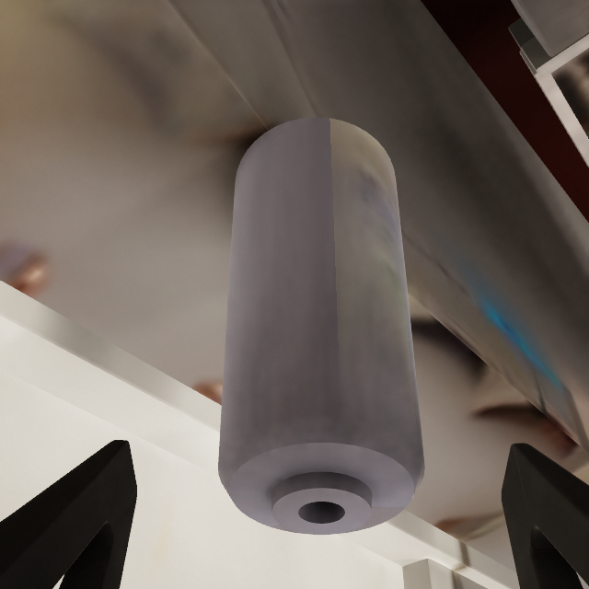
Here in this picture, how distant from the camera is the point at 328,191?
152 mm

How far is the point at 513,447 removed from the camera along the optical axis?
11.0 cm

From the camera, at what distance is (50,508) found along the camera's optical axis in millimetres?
84

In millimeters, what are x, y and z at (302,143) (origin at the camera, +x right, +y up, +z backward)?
(2, 42, -167)

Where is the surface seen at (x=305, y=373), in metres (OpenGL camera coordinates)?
(0.002, -0.015, -0.113)

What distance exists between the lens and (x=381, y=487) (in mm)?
115

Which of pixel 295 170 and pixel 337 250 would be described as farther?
pixel 295 170

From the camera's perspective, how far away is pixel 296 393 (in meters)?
0.111

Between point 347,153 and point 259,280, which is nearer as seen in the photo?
point 259,280

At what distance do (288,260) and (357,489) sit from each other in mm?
52

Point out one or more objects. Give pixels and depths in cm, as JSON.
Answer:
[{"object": "lilac thread spool", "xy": [300, 469], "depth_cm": 11.1}]

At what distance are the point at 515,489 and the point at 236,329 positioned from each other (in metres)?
0.064

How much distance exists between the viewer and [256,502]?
4.72 inches

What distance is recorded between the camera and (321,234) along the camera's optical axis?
0.140 m

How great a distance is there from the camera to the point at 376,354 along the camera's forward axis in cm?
12.0

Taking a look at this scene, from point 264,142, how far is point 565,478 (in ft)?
0.399
